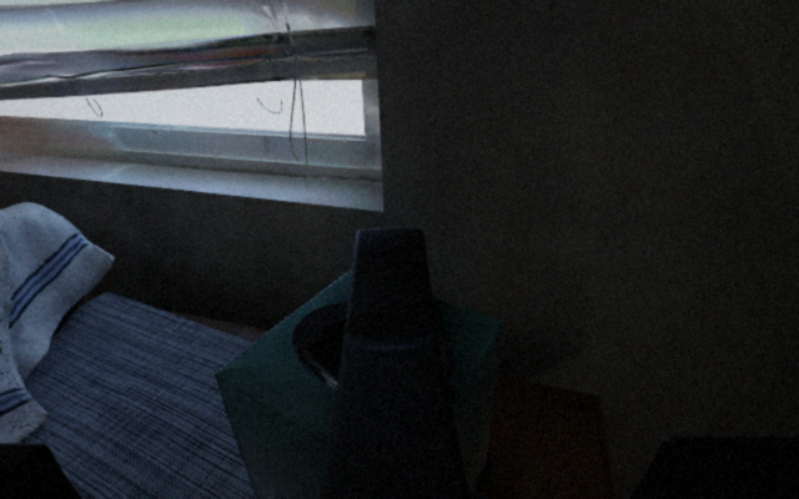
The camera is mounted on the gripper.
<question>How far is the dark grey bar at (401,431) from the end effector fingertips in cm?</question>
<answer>2.6 cm</answer>
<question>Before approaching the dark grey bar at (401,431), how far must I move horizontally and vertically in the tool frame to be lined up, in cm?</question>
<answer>right 0.9 cm and up 2.3 cm</answer>
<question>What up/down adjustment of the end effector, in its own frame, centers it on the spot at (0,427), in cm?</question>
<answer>down 10.4 cm</answer>
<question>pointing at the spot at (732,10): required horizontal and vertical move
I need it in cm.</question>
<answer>right 22.9 cm and up 19.0 cm</answer>
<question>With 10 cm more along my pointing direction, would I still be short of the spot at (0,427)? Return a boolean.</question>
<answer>true</answer>
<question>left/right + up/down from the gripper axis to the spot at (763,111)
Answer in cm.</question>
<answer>right 26.7 cm and up 12.8 cm</answer>
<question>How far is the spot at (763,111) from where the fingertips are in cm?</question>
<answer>34.9 cm</answer>
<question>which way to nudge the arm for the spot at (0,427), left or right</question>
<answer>left</answer>
